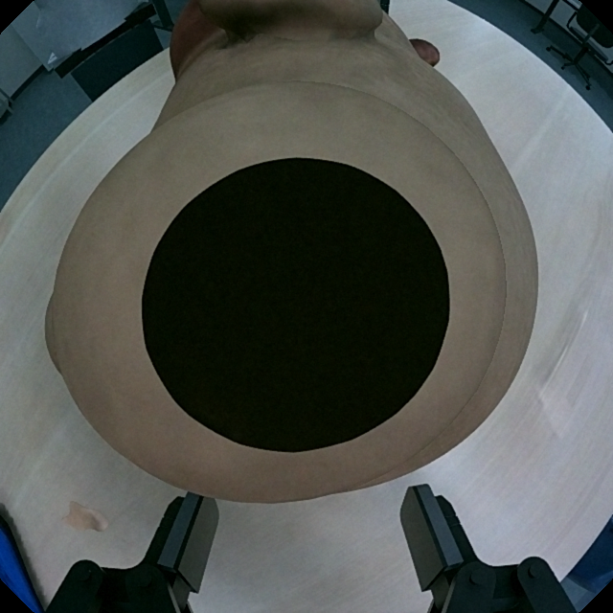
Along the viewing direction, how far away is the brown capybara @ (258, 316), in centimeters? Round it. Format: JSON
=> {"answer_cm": 14}
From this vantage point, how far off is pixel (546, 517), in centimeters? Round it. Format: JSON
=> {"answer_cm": 12}
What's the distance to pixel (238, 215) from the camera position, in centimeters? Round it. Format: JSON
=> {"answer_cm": 14}
